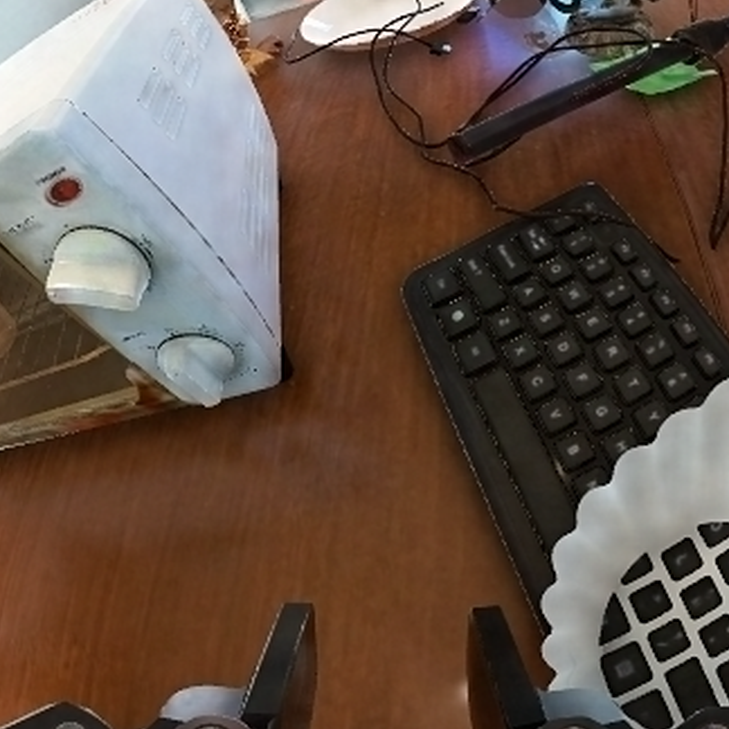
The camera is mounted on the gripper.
### For the log: distance between the white toaster oven seen at (176, 289) and the point at (658, 658), in centimetres?
24.6

### For the log: distance between the point at (111, 262) and the point at (280, 676), in centimetres?
16.0

### For the log: distance between the point at (473, 554) and the point at (493, 379), in centimetres?
8.4

### For the log: distance between the point at (223, 543) and the point at (676, 433), in centimetres?
22.6

### Looking at this photo, what's the depth of the white toaster oven seen at (176, 289), in centimetres?
20.5

### Is the point at (658, 658) less than 10 cm from the camera? (yes/no)
no

